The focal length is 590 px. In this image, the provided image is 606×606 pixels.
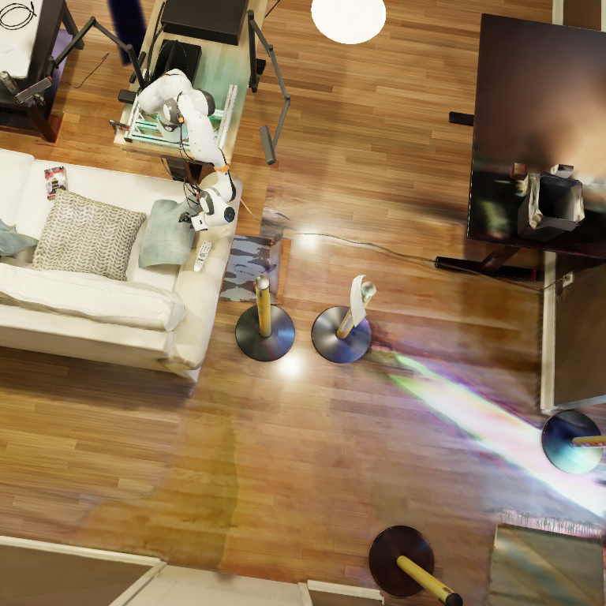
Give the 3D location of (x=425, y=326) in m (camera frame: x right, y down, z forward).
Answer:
(0.759, 0.144, 3.639)

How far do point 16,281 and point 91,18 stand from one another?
1.309m

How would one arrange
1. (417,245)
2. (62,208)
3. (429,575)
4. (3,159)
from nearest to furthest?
(429,575) < (62,208) < (3,159) < (417,245)

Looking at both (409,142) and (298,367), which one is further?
(409,142)

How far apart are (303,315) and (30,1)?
2.539 m

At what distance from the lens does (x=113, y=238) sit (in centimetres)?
303.4

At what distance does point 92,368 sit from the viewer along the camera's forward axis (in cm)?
347.2

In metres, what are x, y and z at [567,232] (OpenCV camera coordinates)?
(1.368, -0.365, 3.041)

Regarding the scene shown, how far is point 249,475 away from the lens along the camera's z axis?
3.357 meters

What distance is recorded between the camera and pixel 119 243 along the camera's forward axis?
3044mm

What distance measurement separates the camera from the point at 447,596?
229.5cm

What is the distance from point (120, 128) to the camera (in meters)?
3.080

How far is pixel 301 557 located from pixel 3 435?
1.820 meters

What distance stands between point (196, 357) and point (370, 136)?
2014 millimetres

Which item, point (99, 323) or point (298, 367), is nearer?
point (99, 323)

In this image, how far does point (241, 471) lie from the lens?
3.360m

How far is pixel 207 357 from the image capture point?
3.523 m
